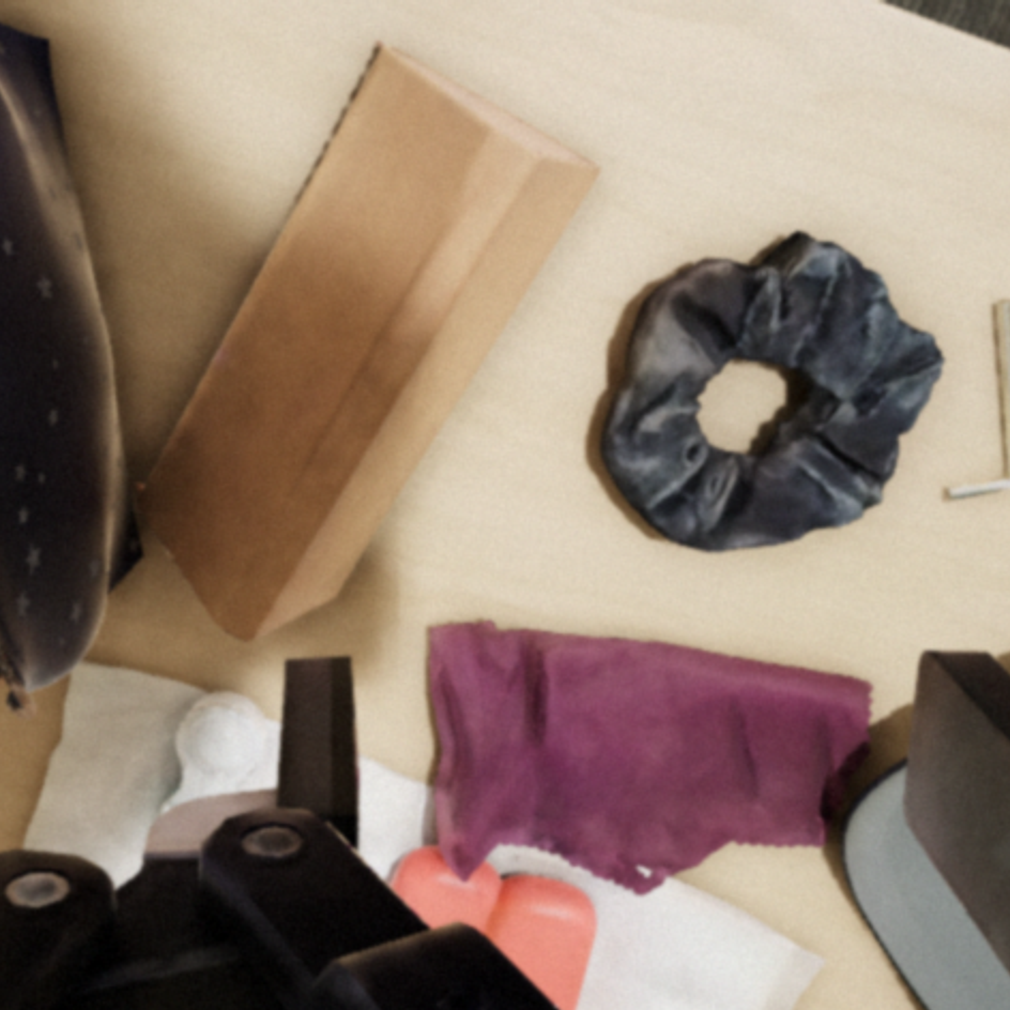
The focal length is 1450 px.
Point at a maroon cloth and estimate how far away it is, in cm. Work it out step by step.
Location: (542, 758)
Endpoints: (443, 748), (849, 782)
Size in pixels = √((849 - 443)² + (782 - 748)²) = 407 px
Real size ≈ 13.4 cm
Depth = focal length × real size / size in pixels = 1450 × 13.4 / 407 = 47.7 cm
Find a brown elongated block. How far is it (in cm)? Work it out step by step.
Location: (409, 257)
Endpoints: (201, 603), (491, 102)
Size in pixels = √((491 - 201)² + (603 - 102)²) = 579 px
Real size ≈ 16.3 cm
Depth = focal length × real size / size in pixels = 1450 × 16.3 / 579 = 40.8 cm
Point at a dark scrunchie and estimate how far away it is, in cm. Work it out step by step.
Location: (681, 473)
Endpoints: (693, 549), (836, 244)
Size in pixels = √((836 - 693)² + (549 - 244)²) = 337 px
Real size ≈ 9.7 cm
Depth = focal length × real size / size in pixels = 1450 × 9.7 / 337 = 41.7 cm
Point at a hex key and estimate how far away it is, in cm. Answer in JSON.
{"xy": [1008, 403], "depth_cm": 43.0}
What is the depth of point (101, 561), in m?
0.43
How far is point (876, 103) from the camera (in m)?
0.41
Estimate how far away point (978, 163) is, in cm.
41.2
